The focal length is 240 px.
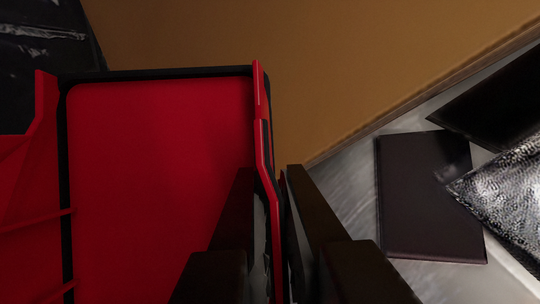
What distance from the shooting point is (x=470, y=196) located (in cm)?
17.5

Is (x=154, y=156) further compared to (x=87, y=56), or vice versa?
(x=87, y=56)

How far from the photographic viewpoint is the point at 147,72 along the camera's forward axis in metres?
0.082

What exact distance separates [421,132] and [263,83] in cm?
18.1

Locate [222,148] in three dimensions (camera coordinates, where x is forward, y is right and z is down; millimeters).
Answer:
(86, -17, -1)

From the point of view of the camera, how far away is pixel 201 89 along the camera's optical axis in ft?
0.282

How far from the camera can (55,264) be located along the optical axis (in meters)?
0.077

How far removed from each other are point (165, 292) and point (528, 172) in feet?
0.758

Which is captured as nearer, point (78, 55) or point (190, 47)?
point (190, 47)

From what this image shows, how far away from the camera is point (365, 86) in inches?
6.72

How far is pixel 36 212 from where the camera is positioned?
7.2 centimetres

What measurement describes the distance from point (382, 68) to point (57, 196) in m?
0.194

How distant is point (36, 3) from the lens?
1.473 ft

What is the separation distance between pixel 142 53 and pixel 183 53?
0.040 m

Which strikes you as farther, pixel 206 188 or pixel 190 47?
pixel 190 47

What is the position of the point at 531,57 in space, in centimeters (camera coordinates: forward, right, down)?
(18.9, 20.9, -7.6)

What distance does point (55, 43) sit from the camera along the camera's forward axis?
526mm
